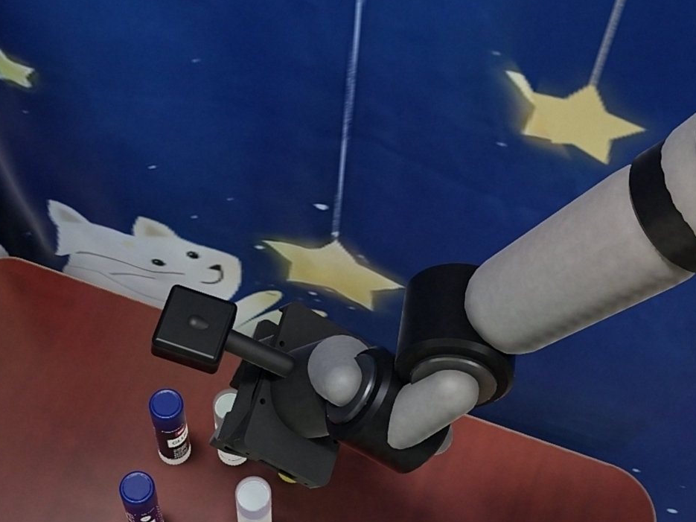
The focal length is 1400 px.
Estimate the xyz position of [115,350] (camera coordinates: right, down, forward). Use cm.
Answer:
(-18.8, 7.2, 113.0)

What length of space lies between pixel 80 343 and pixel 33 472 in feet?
0.372

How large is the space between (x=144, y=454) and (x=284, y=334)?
270 millimetres

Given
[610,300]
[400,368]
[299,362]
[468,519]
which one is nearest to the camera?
[610,300]

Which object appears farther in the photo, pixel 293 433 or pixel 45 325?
pixel 45 325

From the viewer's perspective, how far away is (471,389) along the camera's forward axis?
2.387 ft

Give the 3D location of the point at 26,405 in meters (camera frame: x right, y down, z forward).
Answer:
(-0.255, 0.114, 1.104)

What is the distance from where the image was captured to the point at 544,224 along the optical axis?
69.3 centimetres

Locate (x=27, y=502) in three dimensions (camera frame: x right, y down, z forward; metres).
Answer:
(-0.245, 0.185, 1.067)

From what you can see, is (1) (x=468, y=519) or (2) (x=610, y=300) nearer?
(2) (x=610, y=300)

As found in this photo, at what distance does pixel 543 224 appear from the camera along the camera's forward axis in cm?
69.6

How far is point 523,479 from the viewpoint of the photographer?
1.093 m

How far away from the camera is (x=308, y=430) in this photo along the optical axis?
84.8 centimetres

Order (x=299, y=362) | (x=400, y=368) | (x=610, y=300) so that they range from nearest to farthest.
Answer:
(x=610, y=300), (x=400, y=368), (x=299, y=362)

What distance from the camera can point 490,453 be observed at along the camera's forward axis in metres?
1.102

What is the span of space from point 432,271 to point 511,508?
38.5 centimetres

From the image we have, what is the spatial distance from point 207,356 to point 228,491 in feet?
0.947

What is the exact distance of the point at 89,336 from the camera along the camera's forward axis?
3.723 feet

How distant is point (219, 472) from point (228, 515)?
0.035 m

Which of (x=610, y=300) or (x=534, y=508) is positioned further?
(x=534, y=508)

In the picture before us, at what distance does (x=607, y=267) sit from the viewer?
0.656m

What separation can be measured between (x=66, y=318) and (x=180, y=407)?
0.183m

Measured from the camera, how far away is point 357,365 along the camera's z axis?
0.772m
